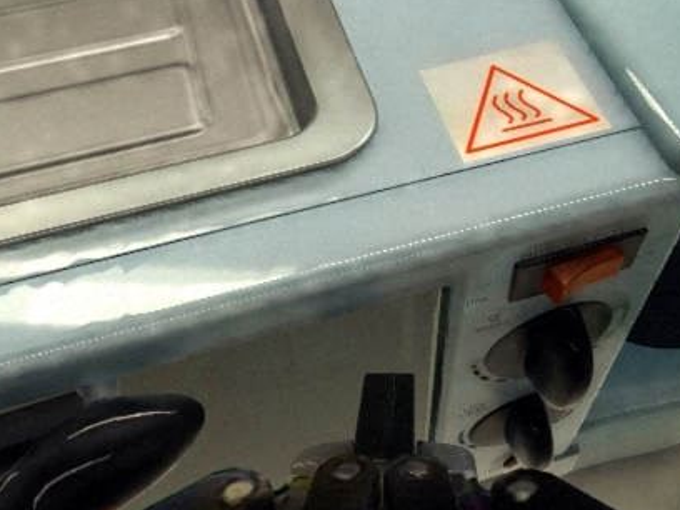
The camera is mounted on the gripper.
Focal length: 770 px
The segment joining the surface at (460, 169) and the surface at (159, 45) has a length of 0.09 m.
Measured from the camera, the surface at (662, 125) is 0.16 m away.
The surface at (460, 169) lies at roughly 0.16 m from the camera.
